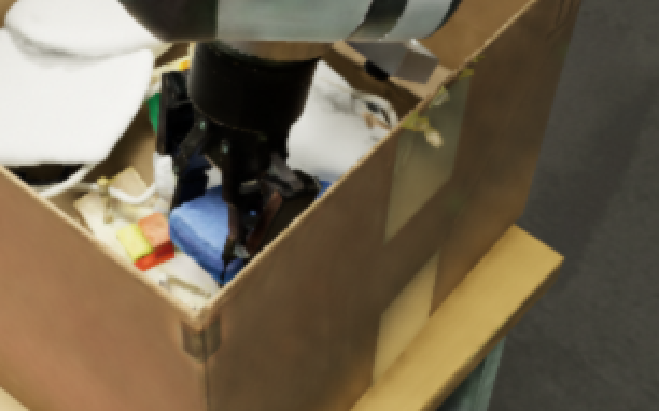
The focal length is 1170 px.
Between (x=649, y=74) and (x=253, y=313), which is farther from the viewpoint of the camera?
(x=649, y=74)

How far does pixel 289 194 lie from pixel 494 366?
0.290m

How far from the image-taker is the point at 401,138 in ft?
1.987

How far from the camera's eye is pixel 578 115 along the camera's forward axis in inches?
80.40

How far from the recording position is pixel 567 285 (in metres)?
1.802

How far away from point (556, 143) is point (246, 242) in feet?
4.389

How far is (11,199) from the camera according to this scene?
0.581 meters

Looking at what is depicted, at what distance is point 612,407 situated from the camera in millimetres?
1665

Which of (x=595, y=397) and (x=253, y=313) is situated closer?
(x=253, y=313)

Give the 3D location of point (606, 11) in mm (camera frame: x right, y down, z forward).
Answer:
(534, -374, 2226)

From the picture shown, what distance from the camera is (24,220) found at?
1.926 ft

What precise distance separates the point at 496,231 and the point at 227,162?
238 mm

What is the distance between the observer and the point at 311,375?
2.250 feet

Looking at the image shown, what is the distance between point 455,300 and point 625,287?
1.017 meters

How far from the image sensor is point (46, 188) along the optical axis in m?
0.897

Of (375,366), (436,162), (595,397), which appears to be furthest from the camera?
(595,397)

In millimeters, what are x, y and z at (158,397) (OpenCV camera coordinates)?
(-88, 98, 610)
